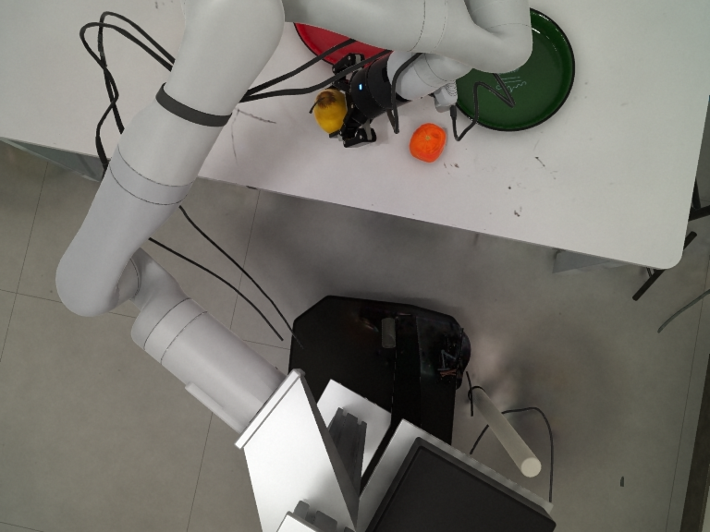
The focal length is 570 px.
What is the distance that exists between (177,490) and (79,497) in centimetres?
27.4

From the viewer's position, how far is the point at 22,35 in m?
1.075

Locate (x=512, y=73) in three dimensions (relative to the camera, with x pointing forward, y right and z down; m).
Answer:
(1.026, 0.282, -0.344)

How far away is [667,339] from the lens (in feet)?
5.077

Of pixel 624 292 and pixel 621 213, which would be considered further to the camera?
pixel 624 292

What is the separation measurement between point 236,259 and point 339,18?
42.89 inches

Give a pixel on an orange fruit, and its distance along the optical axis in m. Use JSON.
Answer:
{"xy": [429, 139], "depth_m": 0.980}

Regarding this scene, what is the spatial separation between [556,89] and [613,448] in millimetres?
1007

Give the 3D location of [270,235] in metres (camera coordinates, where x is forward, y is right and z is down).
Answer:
(1.615, -0.238, -0.084)

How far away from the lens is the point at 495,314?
5.157 feet

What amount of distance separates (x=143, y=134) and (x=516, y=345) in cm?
122.2

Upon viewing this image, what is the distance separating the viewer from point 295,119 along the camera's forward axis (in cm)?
104.1

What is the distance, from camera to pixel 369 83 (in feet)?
2.717

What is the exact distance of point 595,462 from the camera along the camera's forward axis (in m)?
1.531

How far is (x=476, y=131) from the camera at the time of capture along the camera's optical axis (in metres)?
1.025

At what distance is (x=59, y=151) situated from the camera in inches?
56.11

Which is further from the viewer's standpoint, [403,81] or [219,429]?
[219,429]

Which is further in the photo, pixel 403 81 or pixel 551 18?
pixel 551 18
